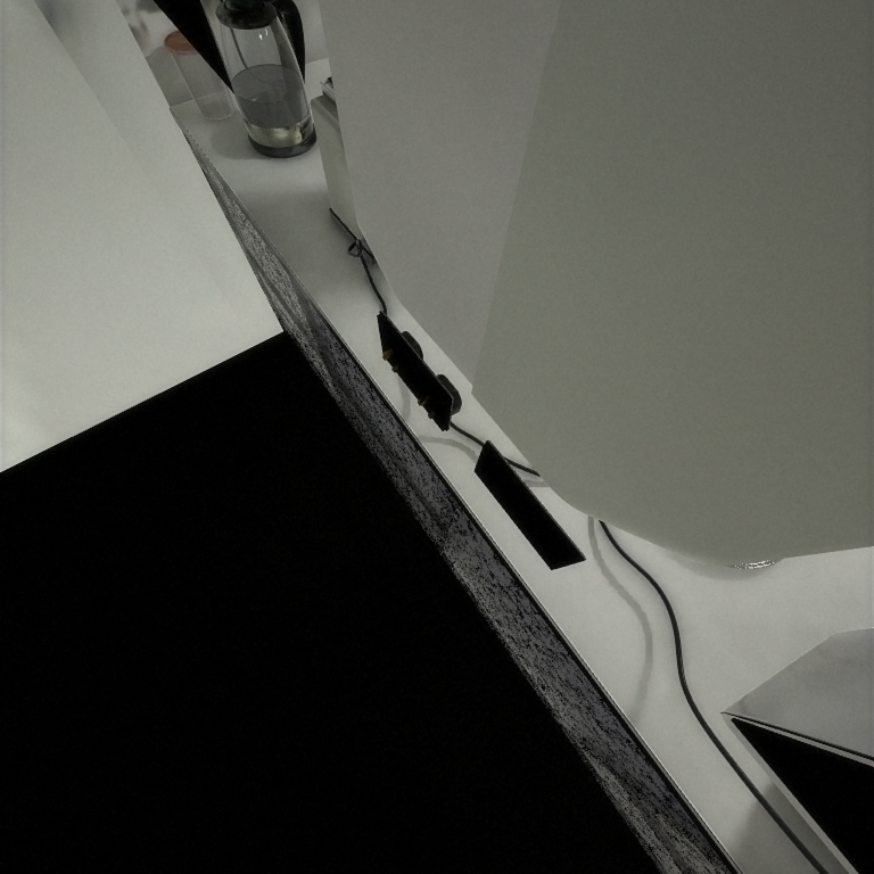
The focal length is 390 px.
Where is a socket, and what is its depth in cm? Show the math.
Position in the image: (419, 386)
Endpoints: (377, 324), (451, 418)
Span in the image = √((451 - 377)² + (418 - 324)²) = 120 px
True span ≈ 14.8 cm
Distance from the camera = focal length × true span / span in the image = 390 × 14.8 / 120 = 48.1 cm
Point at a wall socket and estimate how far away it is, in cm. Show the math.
Position in the image: (514, 496)
Endpoints: (479, 455), (570, 565)
Span in the image = √((570 - 479)² + (565 - 455)²) = 143 px
True span ≈ 14.0 cm
Distance from the camera = focal length × true span / span in the image = 390 × 14.0 / 143 = 38.2 cm
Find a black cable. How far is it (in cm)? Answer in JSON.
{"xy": [667, 604], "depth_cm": 55.3}
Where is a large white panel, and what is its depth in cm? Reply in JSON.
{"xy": [401, 64], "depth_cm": 21.2}
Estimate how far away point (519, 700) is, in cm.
129.1
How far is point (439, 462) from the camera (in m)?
0.66
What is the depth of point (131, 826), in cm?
113.8
